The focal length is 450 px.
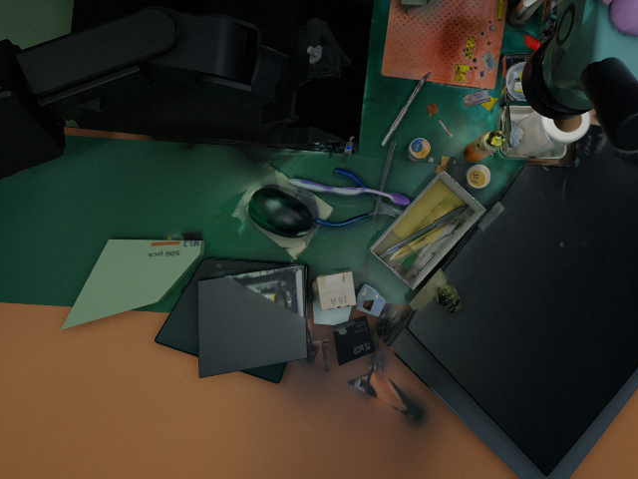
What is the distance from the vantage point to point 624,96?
31.7 cm

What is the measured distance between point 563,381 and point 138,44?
2.270ft

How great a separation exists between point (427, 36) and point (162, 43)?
0.420 metres

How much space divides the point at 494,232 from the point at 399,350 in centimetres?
22.4

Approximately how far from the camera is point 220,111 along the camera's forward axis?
47.48 inches

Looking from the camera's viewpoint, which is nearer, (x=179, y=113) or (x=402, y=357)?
(x=402, y=357)

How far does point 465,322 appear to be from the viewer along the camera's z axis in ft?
2.127

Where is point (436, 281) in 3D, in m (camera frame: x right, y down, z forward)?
(0.170, 0.062, 0.649)

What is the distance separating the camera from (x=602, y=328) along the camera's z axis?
0.639 metres

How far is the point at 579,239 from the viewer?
25.17 inches

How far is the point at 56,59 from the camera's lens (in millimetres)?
431

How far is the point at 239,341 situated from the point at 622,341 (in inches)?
21.99

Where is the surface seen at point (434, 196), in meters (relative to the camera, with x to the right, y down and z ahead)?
(0.177, -0.067, 0.687)

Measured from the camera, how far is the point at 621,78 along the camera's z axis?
334 millimetres

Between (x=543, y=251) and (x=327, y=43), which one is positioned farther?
(x=543, y=251)

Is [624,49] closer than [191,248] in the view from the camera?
Yes

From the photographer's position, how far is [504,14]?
0.681m
